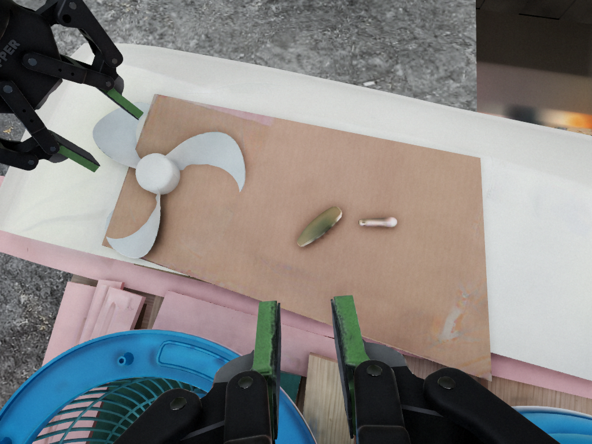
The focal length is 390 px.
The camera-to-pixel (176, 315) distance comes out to 43.9 centimeters.
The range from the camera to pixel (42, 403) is 31.7 centimeters.
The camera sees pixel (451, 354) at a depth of 38.6 centimeters.
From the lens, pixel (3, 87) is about 27.3 centimeters away.
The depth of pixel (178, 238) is 42.6 centimeters.
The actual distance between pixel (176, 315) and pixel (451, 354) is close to 29.2 centimeters.
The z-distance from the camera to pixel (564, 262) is 38.9 centimeters.
